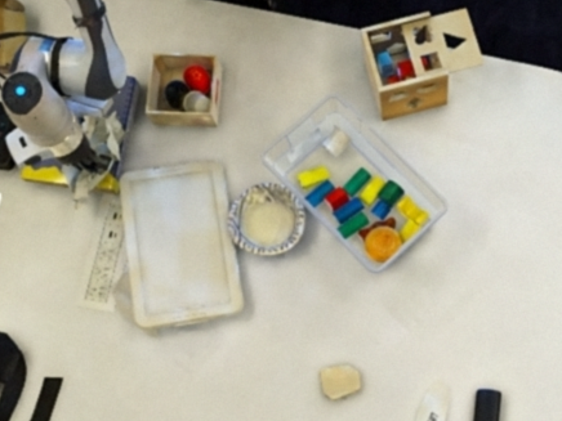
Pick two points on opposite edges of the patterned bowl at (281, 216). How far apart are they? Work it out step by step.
Physical size ≈ 14.8 cm
Edge pixels: (241, 195), (292, 247)
Size in the image = sqrt((292 - 241)^2 + (247 - 195)^2) = 73 px
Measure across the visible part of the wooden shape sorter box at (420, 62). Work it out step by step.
Physical size ≈ 22.3 cm
Edge pixels: (368, 76), (478, 47)
Size in the image = sqrt((478 - 368)^2 + (76 - 47)^2) = 114 px
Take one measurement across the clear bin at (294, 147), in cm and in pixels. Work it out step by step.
Physical size ≈ 33.0 cm
Edge pixels: (295, 123), (413, 241)
Size in the image = sqrt((413 - 295)^2 + (241 - 123)^2) = 167 px
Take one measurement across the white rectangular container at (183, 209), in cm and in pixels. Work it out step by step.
Physical size ≈ 20.1 cm
Edge pixels: (126, 252), (231, 237)
Size in the image = sqrt((231 - 126)^2 + (252 - 237)^2) = 106 px
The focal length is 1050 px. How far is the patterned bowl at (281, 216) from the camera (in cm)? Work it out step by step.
Depth = focal length * physical size / size in the image = 1050 * 14.8 / 73 = 212.9 cm
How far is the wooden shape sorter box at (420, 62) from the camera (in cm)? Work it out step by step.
Depth = focal length * physical size / size in the image = 1050 * 22.3 / 114 = 205.4 cm
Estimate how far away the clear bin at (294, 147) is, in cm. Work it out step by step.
Depth = focal length * physical size / size in the image = 1050 * 33.0 / 167 = 207.5 cm
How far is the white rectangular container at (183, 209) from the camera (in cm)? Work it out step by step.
Depth = focal length * physical size / size in the image = 1050 * 20.1 / 106 = 199.1 cm
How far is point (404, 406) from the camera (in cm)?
199.5
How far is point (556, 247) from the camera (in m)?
2.08
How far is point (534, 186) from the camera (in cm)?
211.8
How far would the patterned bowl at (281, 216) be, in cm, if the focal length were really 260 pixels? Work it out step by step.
Depth = focal length * physical size / size in the image = 260 * 14.8 / 73 = 52.7 cm
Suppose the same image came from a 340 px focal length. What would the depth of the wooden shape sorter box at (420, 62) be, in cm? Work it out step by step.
Depth = focal length * physical size / size in the image = 340 * 22.3 / 114 = 66.5 cm
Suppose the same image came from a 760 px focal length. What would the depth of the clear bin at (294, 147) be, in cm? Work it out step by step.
Depth = focal length * physical size / size in the image = 760 * 33.0 / 167 = 150.2 cm
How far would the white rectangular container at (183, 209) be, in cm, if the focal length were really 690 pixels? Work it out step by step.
Depth = focal length * physical size / size in the image = 690 * 20.1 / 106 = 130.8 cm
